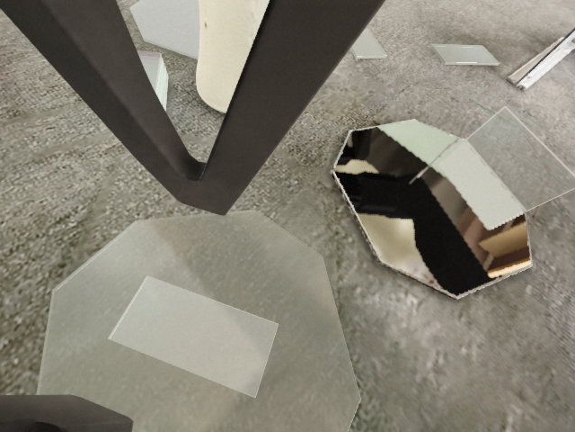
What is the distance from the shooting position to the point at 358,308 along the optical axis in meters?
0.154

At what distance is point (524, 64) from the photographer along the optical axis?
0.345 metres

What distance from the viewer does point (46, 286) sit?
12.2cm

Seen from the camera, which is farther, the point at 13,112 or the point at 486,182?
the point at 486,182

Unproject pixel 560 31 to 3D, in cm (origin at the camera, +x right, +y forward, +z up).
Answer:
(39.8, 42.1, 27.2)

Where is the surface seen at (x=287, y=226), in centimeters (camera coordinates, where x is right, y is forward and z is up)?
(-0.1, 16.8, -0.6)

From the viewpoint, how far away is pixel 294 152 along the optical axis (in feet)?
0.654

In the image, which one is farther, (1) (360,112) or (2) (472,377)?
(1) (360,112)

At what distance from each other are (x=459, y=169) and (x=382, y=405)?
0.182m

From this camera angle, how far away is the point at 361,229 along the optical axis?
0.177 meters

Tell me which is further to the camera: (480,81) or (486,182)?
(480,81)

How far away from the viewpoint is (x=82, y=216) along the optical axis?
0.466 ft

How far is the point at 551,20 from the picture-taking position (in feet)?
1.433

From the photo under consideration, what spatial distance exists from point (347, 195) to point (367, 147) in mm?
53

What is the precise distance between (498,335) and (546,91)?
12.30 inches

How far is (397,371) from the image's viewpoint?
0.142m

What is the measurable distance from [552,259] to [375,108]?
0.173 metres
